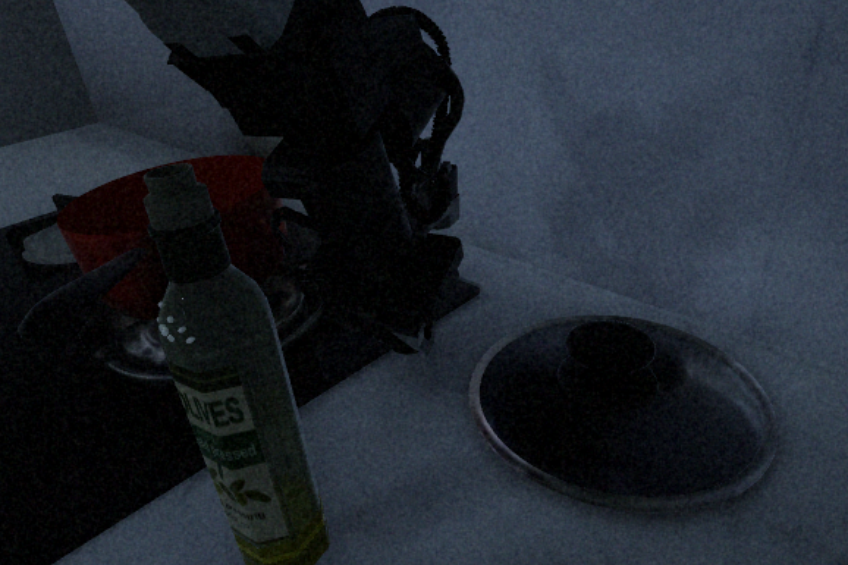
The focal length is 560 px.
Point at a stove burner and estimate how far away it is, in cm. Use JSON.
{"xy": [100, 338], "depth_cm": 49.8}
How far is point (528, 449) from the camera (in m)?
0.35
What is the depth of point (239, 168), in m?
0.57
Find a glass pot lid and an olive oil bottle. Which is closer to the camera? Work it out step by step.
Glass pot lid: at (536, 410), depth ≈ 37.3 cm
Olive oil bottle: at (260, 507), depth ≈ 27.5 cm
Compare the depths: 27.5 < 37.3
Answer: olive oil bottle
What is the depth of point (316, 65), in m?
0.24
